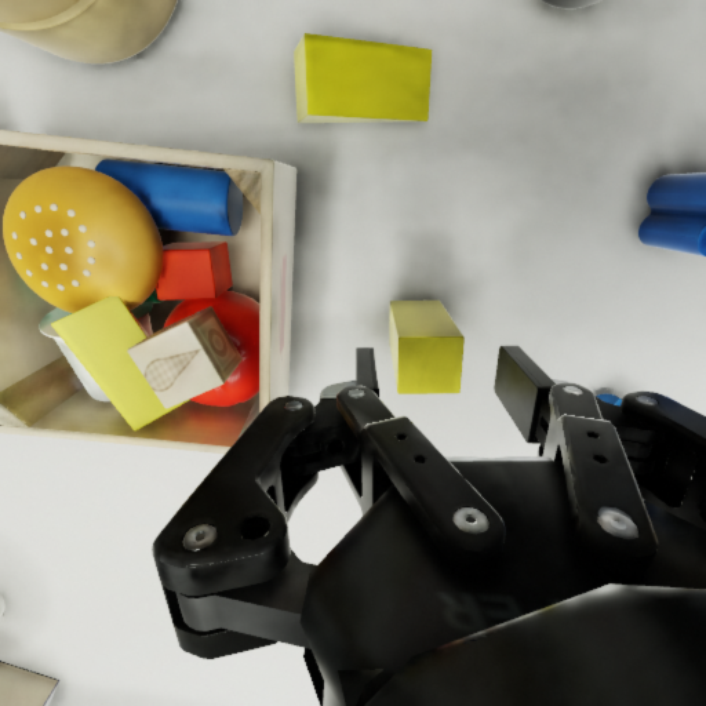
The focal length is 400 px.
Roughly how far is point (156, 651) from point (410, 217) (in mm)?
407

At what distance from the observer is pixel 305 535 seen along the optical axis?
0.980 ft

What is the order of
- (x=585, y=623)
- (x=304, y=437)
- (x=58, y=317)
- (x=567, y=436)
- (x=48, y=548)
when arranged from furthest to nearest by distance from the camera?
(x=48, y=548) > (x=58, y=317) > (x=304, y=437) > (x=567, y=436) > (x=585, y=623)

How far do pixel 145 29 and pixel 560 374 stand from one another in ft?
0.898

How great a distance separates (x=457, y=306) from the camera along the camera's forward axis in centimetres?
23.3

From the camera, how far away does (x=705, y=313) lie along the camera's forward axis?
0.234 m

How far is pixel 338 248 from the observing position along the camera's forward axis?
0.221 metres

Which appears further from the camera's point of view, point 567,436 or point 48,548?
point 48,548

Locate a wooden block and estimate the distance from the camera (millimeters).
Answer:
(173, 375), 168 millimeters

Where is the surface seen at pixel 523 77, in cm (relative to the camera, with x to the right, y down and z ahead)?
(8.0, -13.0, 19.1)

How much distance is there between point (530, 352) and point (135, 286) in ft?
0.704

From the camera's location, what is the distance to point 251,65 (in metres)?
0.190

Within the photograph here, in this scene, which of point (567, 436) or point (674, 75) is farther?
point (674, 75)

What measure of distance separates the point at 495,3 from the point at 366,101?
0.235 feet

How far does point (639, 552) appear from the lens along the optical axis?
0.065 metres

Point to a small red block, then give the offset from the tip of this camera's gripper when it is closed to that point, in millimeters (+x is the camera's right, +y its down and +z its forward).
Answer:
(196, 261), offset (-108, -48, 20)

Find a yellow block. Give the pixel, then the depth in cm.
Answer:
(425,328), 18.5 cm

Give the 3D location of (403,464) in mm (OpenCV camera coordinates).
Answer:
(11, 23, 85)

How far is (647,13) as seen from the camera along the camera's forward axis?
0.182 m

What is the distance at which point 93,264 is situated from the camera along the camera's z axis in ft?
0.553
